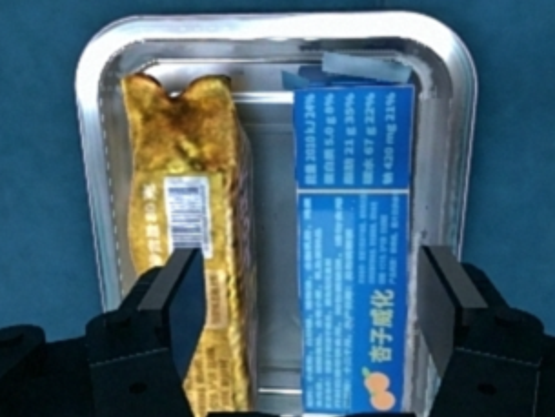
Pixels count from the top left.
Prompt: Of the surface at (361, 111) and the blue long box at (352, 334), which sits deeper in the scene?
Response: blue long box at (352, 334)

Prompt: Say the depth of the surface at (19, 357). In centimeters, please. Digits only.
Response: 10.1

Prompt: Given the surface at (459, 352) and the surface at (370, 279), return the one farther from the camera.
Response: surface at (370, 279)

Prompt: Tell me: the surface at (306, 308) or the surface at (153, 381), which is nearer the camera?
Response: surface at (153, 381)

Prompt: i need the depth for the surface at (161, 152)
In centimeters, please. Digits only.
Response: 25.2

